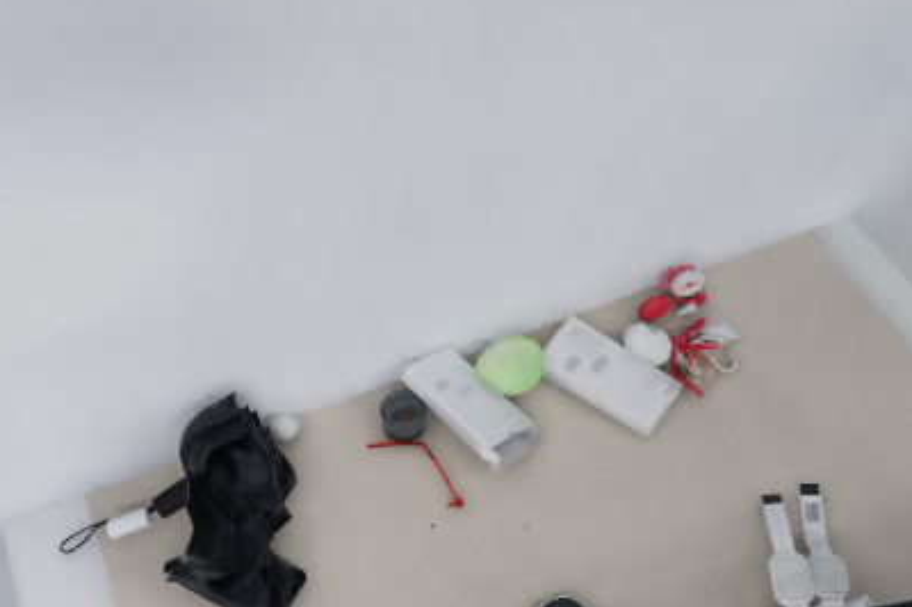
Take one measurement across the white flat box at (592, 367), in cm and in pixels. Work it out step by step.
Actual span ~ 19.5 cm
Edges: (549, 340), (665, 413)
Span in pixels = sqrt((665 - 549)**2 + (413 - 340)**2) = 137 px
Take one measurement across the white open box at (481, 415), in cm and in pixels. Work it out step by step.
Actual span ~ 19.6 cm
Edges: (422, 358), (523, 456)
Span in pixels = sqrt((523 - 422)**2 + (456 - 358)**2) = 141 px
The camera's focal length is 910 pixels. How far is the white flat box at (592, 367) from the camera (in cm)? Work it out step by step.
Depth = focal length * actual span / span in pixels = 910 * 19.5 / 137 = 129.5 cm
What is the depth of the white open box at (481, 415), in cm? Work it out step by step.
Depth = focal length * actual span / span in pixels = 910 * 19.6 / 141 = 126.5 cm
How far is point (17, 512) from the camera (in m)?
1.195
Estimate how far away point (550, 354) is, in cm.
131.5
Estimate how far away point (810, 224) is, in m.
1.480
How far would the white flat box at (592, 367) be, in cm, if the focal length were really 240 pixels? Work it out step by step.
Depth = focal length * actual span / span in pixels = 240 * 19.5 / 137 = 34.2 cm
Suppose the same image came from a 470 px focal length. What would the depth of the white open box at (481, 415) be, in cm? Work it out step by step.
Depth = focal length * actual span / span in pixels = 470 * 19.6 / 141 = 65.3 cm
